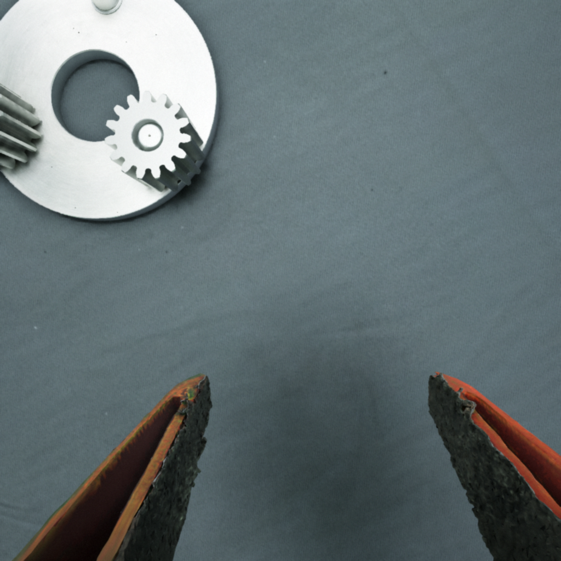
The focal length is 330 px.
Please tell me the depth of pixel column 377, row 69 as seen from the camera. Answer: 7.4 inches
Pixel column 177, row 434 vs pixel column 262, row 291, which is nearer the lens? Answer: pixel column 177, row 434
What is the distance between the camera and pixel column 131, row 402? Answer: 7.7 inches
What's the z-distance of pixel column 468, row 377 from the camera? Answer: 7.4 inches
